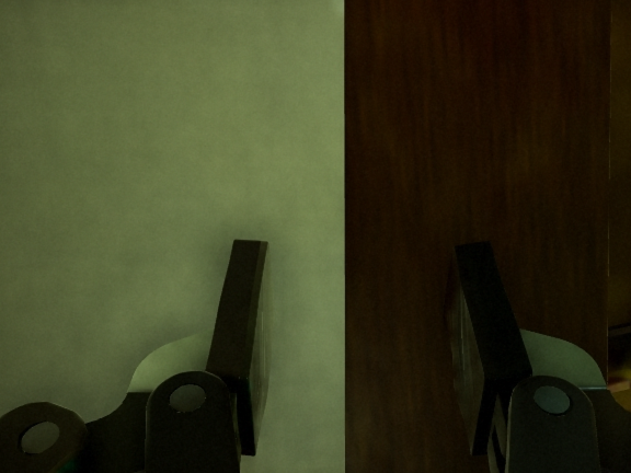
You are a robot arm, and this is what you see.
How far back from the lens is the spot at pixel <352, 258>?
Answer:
0.167 m
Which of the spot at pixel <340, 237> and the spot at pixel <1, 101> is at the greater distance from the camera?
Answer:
the spot at pixel <340, 237>
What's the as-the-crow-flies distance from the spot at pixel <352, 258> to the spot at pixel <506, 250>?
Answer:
0.048 m
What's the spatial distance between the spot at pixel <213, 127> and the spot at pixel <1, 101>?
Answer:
0.043 m
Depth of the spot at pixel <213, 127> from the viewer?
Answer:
0.148 m
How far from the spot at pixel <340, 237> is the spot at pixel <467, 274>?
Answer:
0.048 m
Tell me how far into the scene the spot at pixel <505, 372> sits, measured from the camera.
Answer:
0.099 m
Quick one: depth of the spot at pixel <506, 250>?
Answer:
0.183 m
